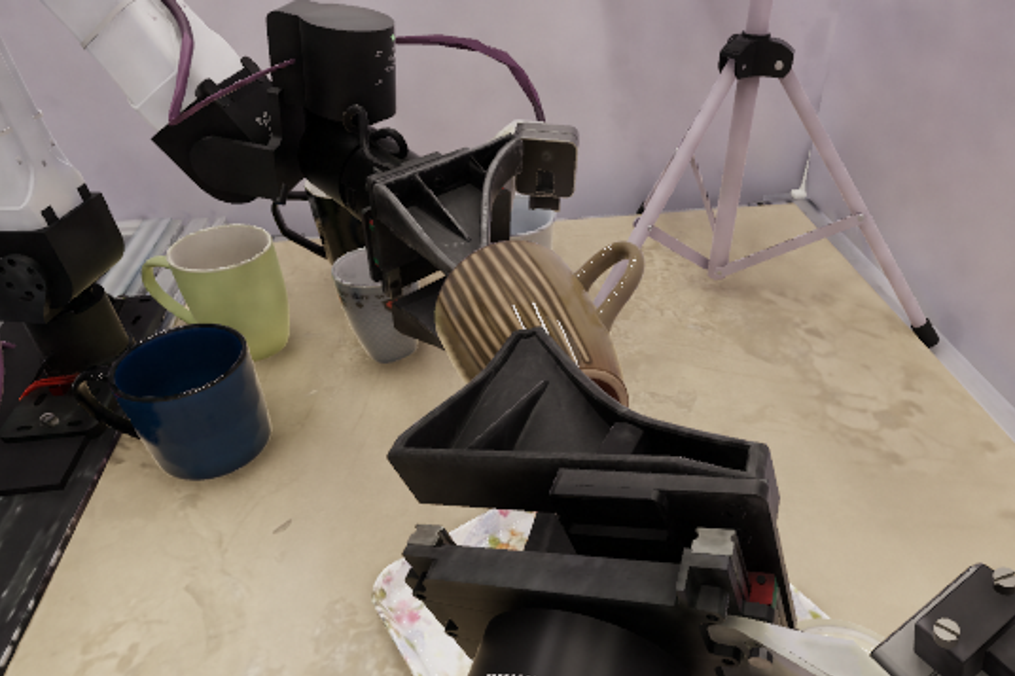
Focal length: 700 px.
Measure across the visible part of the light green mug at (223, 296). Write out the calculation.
True size ≈ 10.9 cm
Edges: (173, 314), (283, 277)
Size in pixels = √((283 − 173)² + (314 − 277)²) = 116 px
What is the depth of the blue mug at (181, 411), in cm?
51.4
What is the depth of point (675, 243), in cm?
65.9
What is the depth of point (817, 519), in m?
0.500
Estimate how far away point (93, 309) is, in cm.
57.2
